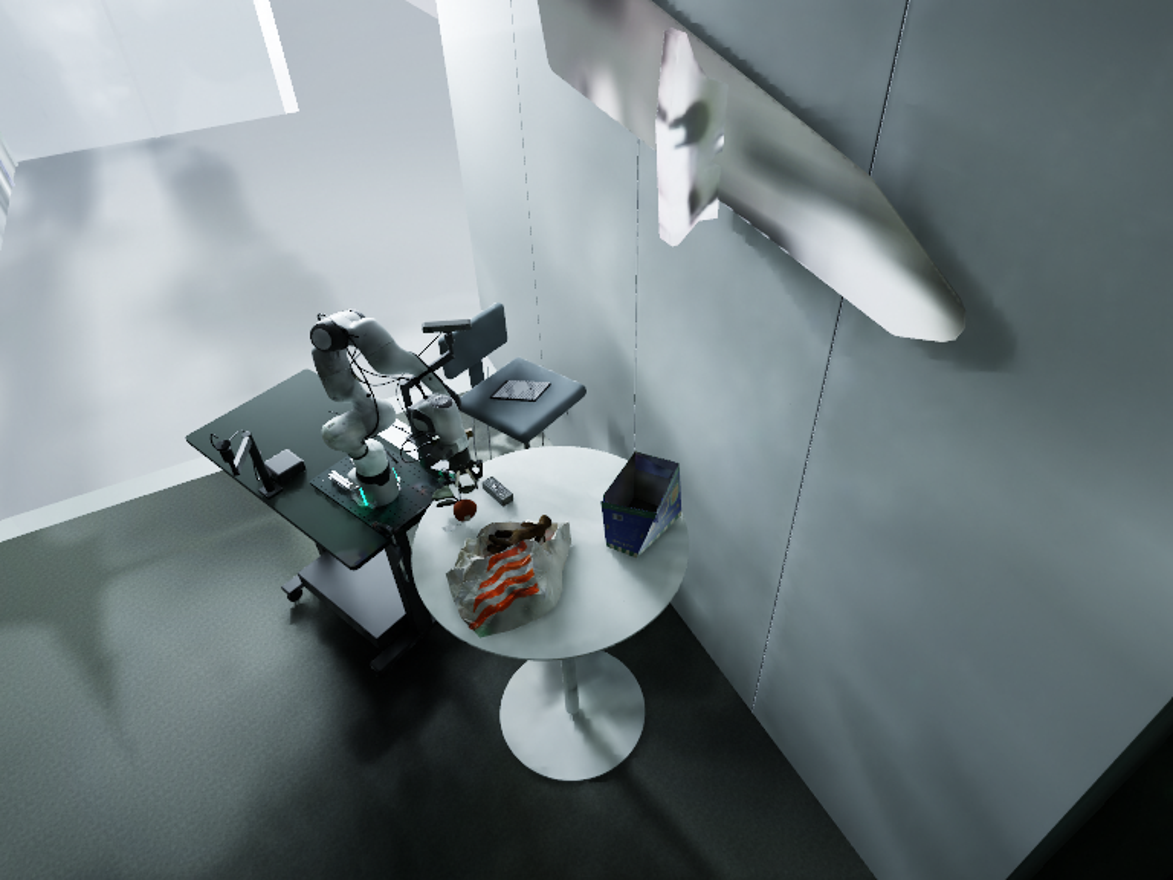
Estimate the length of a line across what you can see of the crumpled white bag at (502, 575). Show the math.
Real span ≈ 37.4 cm
Edge pixels: (449, 589), (566, 560)
Span in the image = √((566 − 449)² + (589 − 560)²) = 121 px
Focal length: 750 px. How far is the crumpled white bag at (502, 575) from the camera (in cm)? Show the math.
Distance = focal length × real span ÷ span in the image = 750 × 37.4 ÷ 121 = 231.8 cm
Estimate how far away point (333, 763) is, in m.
3.023
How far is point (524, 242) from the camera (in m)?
3.721
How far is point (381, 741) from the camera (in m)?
3.085
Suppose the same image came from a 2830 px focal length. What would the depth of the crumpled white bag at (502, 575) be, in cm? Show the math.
Distance = focal length × real span ÷ span in the image = 2830 × 37.4 ÷ 121 = 874.7 cm
